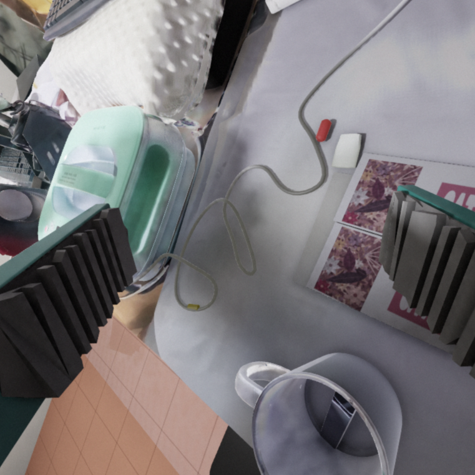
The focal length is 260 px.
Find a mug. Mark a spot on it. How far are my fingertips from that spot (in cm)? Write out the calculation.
Where the fingertips would meet: pixel (252, 233), depth ~ 8.1 cm
Mug: pixel (354, 472), depth ~ 20.1 cm
Forward = object depth - fingertip depth = 20.1 - 8.1 = 12.0 cm
Right of the fingertips ~ 8.5 cm
Down from the fingertips ~ 17.8 cm
Total distance = sqrt(forward**2 + right**2 + down**2) = sqrt(12.0**2 + 8.5**2 + 17.8**2) = 23.1 cm
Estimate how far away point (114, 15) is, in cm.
35.5
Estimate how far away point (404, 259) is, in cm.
6.7
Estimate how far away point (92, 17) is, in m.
0.425
